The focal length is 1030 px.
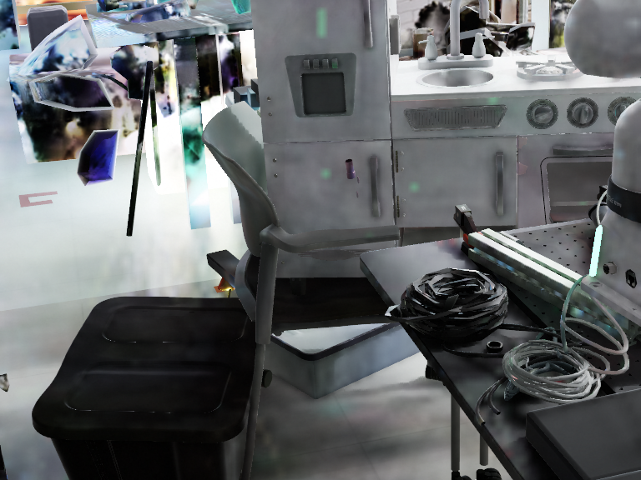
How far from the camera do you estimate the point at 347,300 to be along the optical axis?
2.139 m

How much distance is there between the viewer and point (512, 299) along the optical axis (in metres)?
1.440

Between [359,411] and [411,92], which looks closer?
[411,92]

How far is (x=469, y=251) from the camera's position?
1547 millimetres

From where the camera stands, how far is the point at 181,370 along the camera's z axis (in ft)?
7.402

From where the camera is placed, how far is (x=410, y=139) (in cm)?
200.7

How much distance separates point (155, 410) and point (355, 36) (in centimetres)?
85.6

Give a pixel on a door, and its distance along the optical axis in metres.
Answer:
(448,172), 2.025 metres

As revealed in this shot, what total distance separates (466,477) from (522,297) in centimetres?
92.4

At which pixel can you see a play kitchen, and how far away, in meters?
(474, 111), 1.972 meters

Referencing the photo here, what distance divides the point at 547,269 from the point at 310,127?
744 mm

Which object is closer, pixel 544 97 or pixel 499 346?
pixel 499 346

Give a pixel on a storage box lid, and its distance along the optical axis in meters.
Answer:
[164,348], 2.332 meters

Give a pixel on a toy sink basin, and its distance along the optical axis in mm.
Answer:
[446, 76], 2130 mm

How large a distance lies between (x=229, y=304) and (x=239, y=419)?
48.8 cm

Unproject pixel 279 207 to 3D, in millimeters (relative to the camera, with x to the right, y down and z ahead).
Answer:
(-84, -67, 2096)

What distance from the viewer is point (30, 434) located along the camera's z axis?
100.60 inches

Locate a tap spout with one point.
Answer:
(456, 4)

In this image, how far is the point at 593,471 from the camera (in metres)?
1.021

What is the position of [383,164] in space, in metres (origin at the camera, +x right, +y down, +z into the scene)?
(0.124, -0.149, 2.035)

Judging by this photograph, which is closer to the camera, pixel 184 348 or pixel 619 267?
pixel 619 267

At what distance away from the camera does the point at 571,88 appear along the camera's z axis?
1.931 meters
